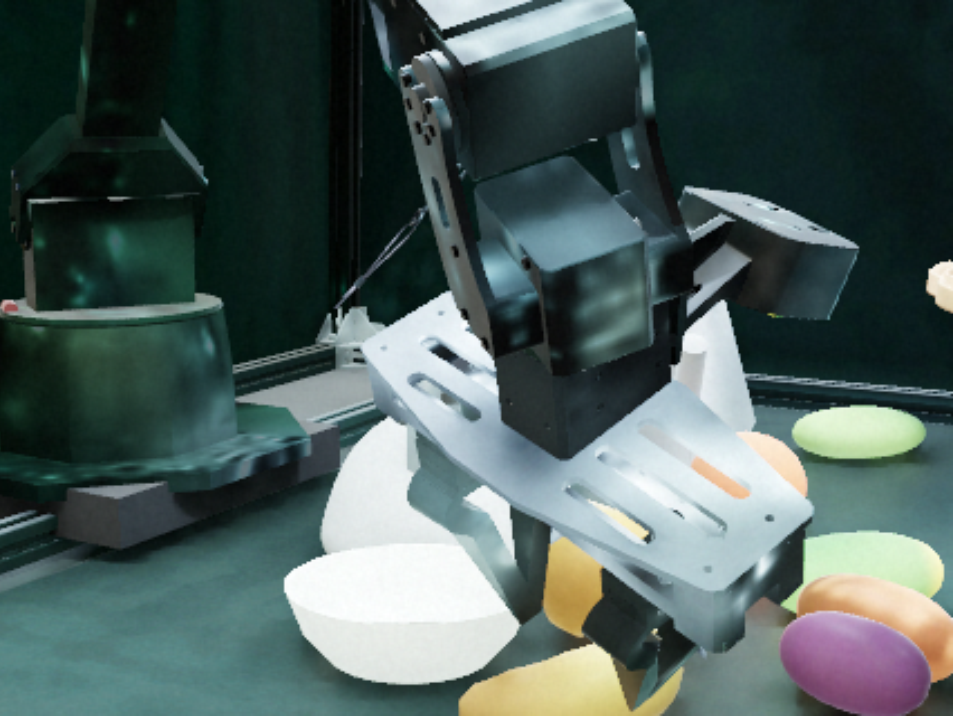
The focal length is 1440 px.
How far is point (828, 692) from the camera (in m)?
0.509
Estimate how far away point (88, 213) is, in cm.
77.5
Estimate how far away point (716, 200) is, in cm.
44.9
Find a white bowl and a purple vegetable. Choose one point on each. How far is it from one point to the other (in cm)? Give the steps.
White bowl: pixel (365, 603), depth ≈ 61.4 cm
Purple vegetable: pixel (851, 676), depth ≈ 50.1 cm
Offset in the image plane ≈ 17.0 cm
Depth offset = 61.4 - 50.1 = 11.3 cm
Straight-line distance = √(offset in the image plane² + depth offset²) = √(17.0² + 11.3²) = 20.4 cm
